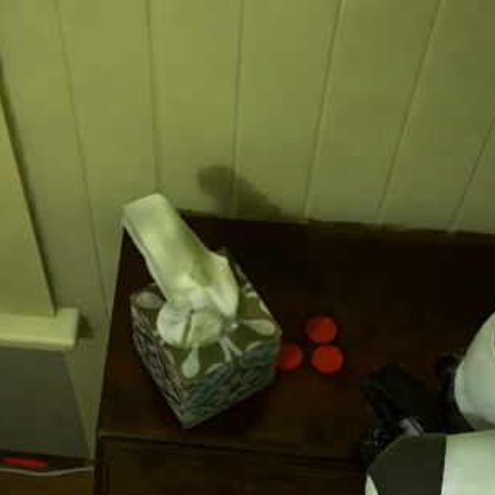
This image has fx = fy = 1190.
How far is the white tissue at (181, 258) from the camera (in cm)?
117.0
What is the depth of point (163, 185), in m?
1.355
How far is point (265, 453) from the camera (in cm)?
124.6
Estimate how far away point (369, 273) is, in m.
1.316
